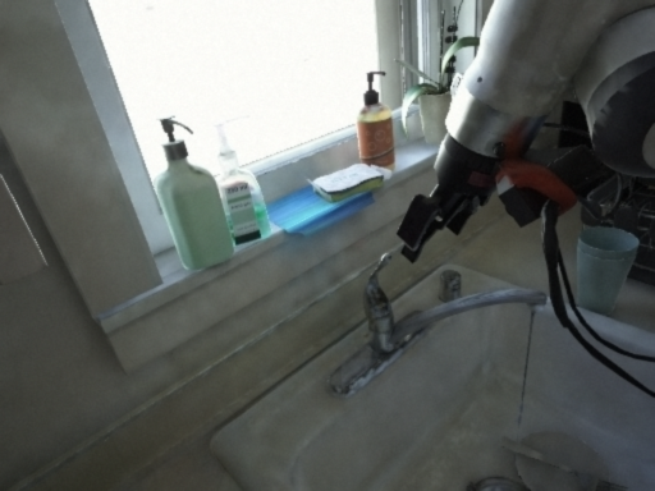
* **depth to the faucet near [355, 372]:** 72 centimetres
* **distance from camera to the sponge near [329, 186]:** 74 centimetres
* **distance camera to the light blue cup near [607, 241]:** 79 centimetres
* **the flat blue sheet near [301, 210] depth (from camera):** 72 centimetres
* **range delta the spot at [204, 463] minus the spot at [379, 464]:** -12 centimetres
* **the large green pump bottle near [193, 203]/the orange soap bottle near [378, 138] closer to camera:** the large green pump bottle
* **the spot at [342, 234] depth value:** 78 centimetres
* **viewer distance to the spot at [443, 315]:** 68 centimetres
